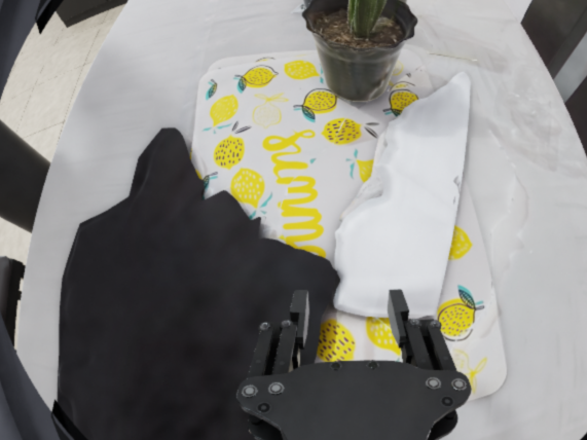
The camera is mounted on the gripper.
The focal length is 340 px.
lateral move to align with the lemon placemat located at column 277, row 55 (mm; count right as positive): -84
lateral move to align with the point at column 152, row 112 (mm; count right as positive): -245
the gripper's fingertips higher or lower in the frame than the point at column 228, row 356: higher
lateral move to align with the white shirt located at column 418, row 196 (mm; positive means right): +77
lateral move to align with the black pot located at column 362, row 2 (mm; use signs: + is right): +19
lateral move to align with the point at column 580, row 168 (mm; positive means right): +326
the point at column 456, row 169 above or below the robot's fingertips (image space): above
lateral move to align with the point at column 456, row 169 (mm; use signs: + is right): +125
